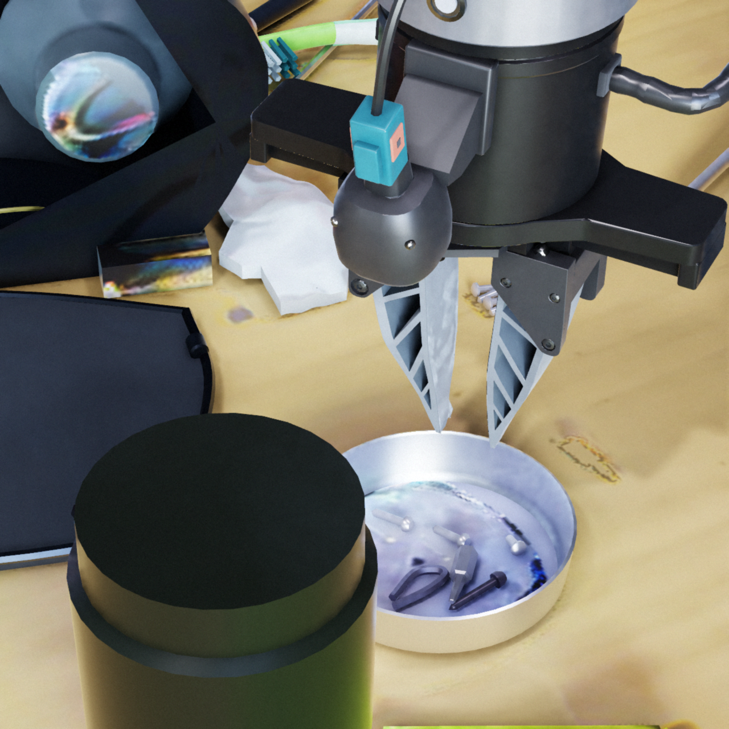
closer to viewer pixel [334, 613] vs pixel [397, 339] = Pixel [334, 613]
d(the screw near [497, 576], pixel [425, 41]) = 19.2 centimetres
straight-line distance pixel [492, 159] to pixel [397, 339] = 9.7 centimetres
spatial distance pixel [177, 668] to pixel [334, 613] = 3.7 centimetres
distance from pixel [356, 47] to pixel [389, 90] = 35.4 centimetres
camera depth of the screw near [497, 576] = 76.6 centimetres
pixel [492, 159] camera distance = 66.6 centimetres
pixel [389, 90] camera depth = 67.4 centimetres
